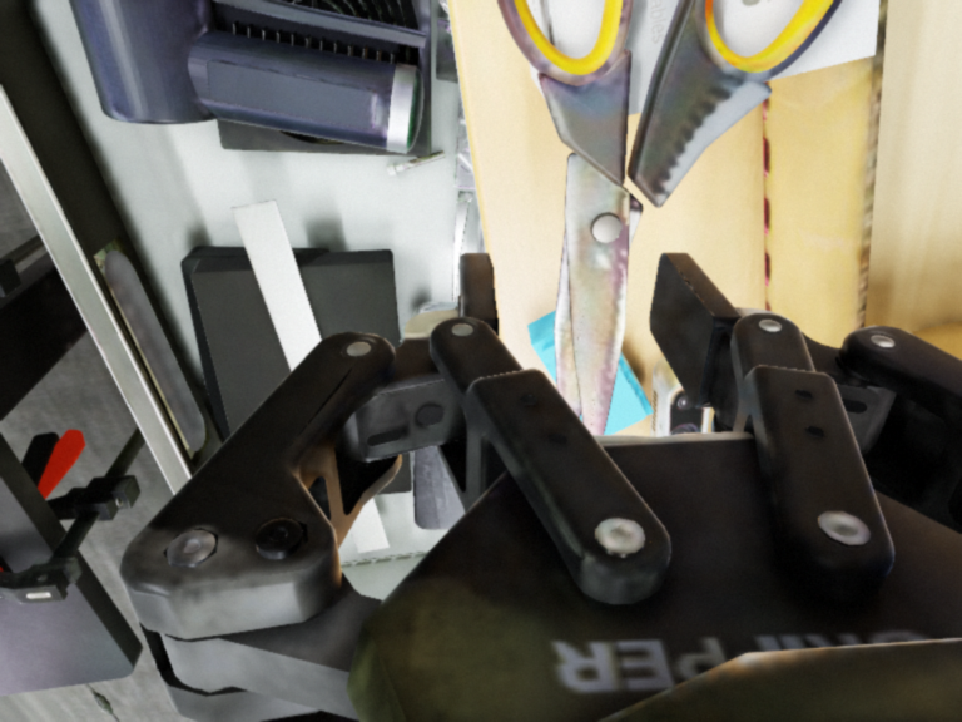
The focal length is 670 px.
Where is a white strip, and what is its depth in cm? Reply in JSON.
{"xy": [272, 273], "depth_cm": 41.2}
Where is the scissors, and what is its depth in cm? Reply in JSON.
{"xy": [585, 339], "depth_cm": 20.8}
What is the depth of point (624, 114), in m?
0.171
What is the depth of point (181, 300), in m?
0.464
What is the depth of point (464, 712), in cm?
6.3
